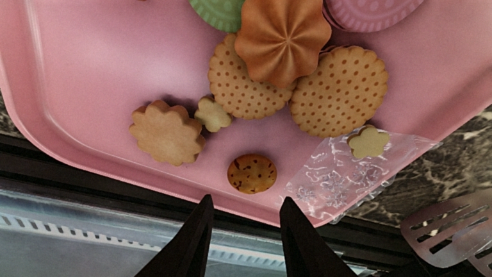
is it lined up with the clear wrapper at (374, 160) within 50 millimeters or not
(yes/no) No.
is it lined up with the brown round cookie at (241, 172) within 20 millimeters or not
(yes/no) Yes.
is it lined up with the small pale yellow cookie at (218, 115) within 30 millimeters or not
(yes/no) No.
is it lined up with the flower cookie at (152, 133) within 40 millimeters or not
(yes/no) No.
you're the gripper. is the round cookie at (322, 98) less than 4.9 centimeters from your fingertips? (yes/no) No.
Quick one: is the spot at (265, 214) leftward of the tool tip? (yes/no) No.
